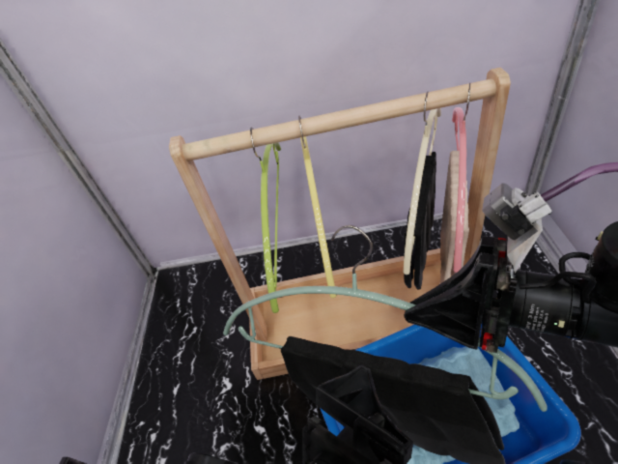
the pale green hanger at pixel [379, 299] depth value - 46.9 cm
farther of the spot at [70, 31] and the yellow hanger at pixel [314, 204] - the spot at [70, 31]
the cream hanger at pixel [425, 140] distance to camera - 69.7 cm
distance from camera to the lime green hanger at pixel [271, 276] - 62.7 cm
